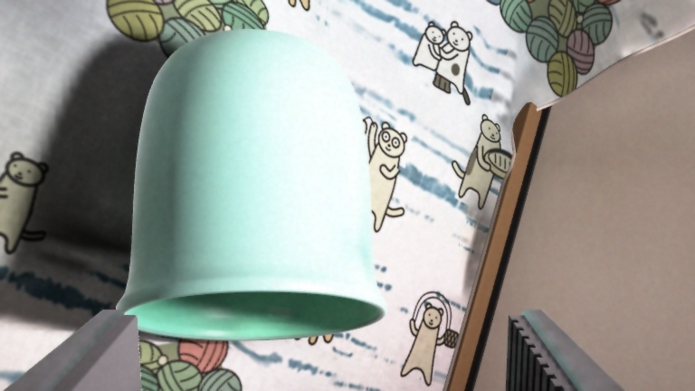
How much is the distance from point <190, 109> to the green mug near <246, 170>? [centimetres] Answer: 2.8 centimeters
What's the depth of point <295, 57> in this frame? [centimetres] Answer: 22.5 centimeters
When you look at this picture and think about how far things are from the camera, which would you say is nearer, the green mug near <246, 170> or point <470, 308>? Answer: the green mug near <246, 170>
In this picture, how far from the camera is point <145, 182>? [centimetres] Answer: 21.9 centimeters
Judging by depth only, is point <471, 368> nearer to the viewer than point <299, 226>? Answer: no
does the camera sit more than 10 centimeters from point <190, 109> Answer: yes
